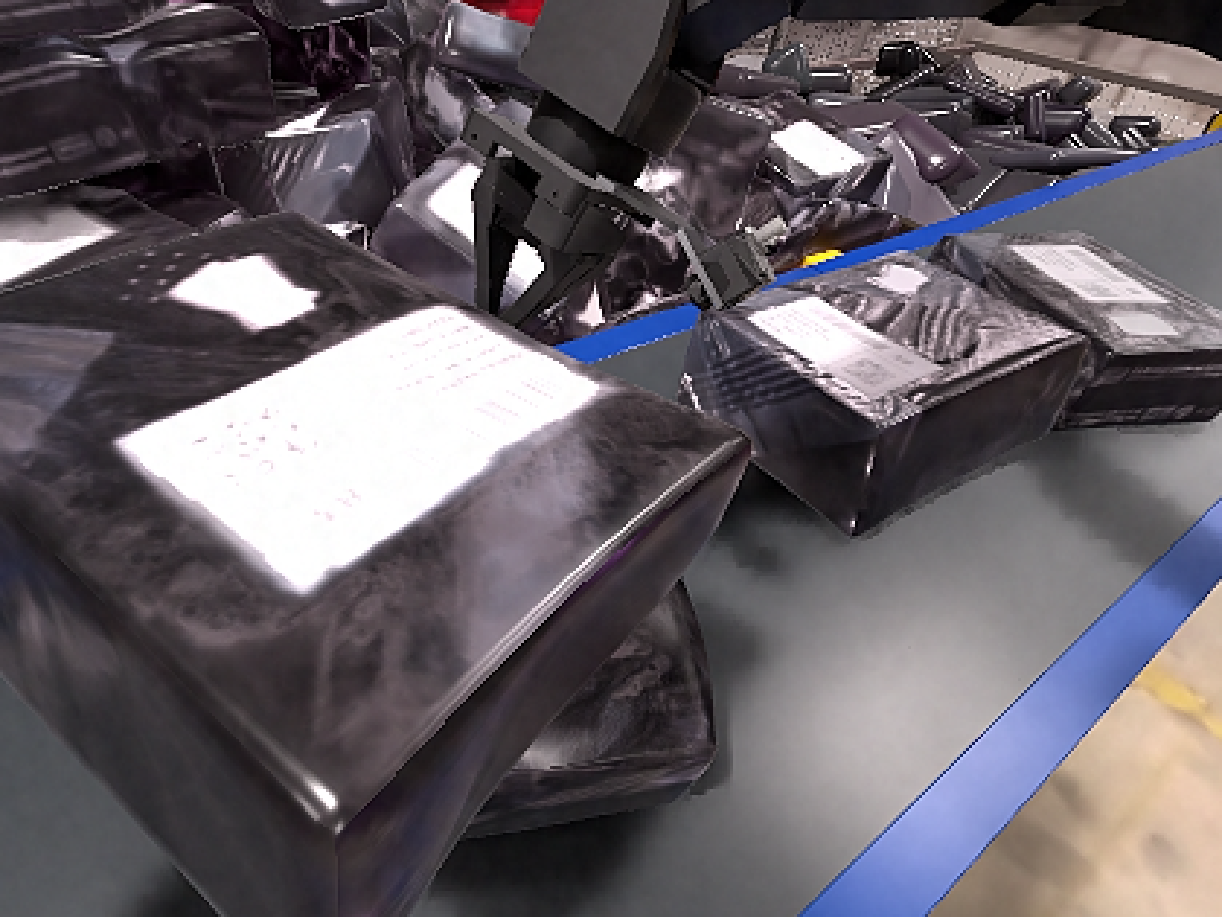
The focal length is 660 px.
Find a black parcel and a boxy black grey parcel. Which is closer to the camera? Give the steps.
Black parcel: pixel (269, 598), depth ~ 18.8 cm
Boxy black grey parcel: pixel (897, 342), depth ~ 62.6 cm
Comparison: 18.8 < 62.6
Closer to the camera: black parcel
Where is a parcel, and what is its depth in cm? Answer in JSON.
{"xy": [187, 50], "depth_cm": 67.4}
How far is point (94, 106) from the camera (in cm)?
63.0
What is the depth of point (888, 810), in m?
0.428
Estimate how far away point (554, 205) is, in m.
0.265
